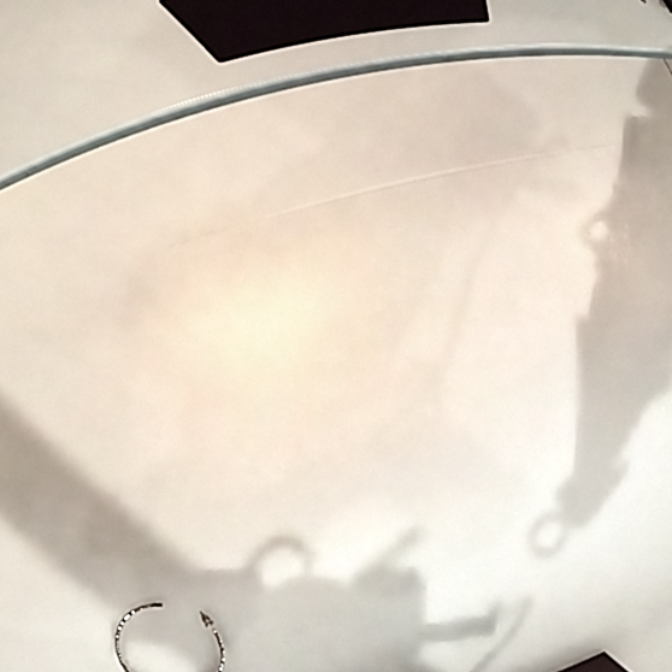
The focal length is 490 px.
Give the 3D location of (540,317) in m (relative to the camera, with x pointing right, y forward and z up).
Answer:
(0.099, 0.221, 0.010)

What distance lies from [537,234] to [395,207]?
0.073 meters

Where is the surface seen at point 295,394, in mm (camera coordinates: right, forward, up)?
(-17, 205, -25)

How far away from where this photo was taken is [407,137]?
0.726ft

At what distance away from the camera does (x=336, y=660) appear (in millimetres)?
196

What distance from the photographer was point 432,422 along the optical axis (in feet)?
0.691

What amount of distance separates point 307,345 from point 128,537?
0.119m

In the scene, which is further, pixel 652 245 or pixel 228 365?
pixel 652 245

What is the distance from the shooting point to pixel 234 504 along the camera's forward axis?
19.7 centimetres

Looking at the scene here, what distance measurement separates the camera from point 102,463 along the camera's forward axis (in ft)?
0.629

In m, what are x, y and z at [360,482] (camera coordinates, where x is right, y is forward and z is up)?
(0.011, 0.205, -0.063)

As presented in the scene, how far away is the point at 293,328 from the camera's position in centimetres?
20.7

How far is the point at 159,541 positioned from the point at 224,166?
0.172m

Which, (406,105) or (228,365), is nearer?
(228,365)

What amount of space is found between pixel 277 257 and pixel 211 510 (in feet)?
0.374

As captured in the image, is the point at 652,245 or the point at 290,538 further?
the point at 652,245

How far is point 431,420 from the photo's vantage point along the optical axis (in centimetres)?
21.1

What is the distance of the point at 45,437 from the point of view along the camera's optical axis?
0.621 feet

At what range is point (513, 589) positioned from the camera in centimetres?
20.9

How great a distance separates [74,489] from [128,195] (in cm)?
13.7

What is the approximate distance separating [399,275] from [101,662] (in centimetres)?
23.7
